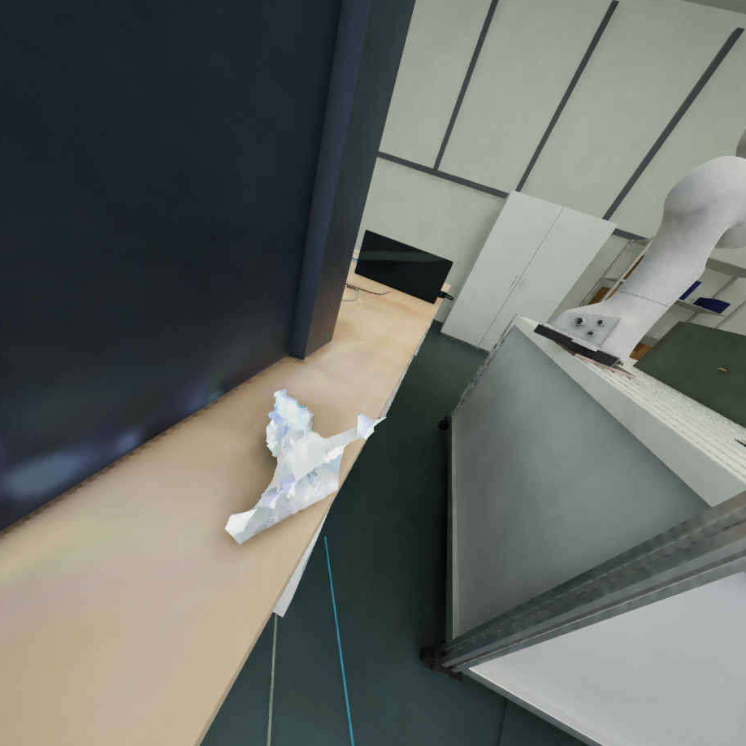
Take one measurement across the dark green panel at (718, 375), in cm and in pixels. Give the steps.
Real size ≈ 19.7 cm
Edge pixels: (703, 404), (742, 334)
Size in the image = sqrt((742 - 703)^2 + (404 - 334)^2) = 80 px
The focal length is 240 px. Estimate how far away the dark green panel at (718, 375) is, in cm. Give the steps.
Distance from the camera = focal length * real size / size in the image = 240 * 19.7 / 80 = 59.1 cm
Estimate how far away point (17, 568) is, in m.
0.096
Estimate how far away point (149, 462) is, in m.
0.144
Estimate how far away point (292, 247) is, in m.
0.207
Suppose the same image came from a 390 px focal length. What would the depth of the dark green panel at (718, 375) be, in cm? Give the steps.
Distance from the camera = focal length * real size / size in the image = 390 * 19.7 / 80 = 96.0 cm
